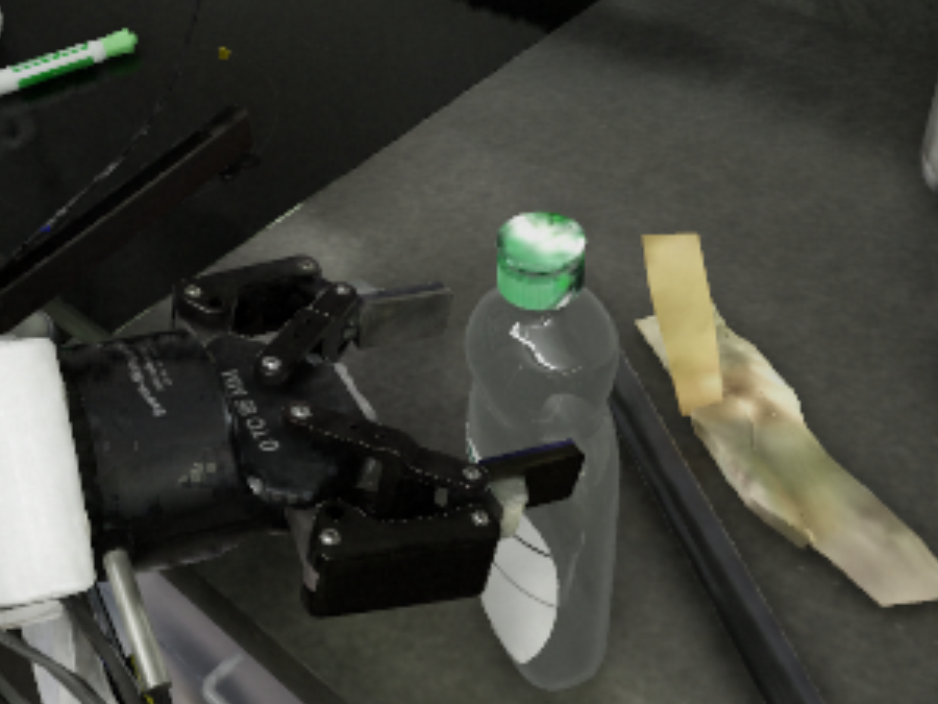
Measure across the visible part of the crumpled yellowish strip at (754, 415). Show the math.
Actual span ≈ 18.9 cm
Edge pixels: (647, 272), (896, 603)
Span in the image = √((896 - 647)² + (603 - 272)²) = 414 px
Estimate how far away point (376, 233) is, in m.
0.817
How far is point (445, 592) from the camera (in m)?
0.381
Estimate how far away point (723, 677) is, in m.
0.558
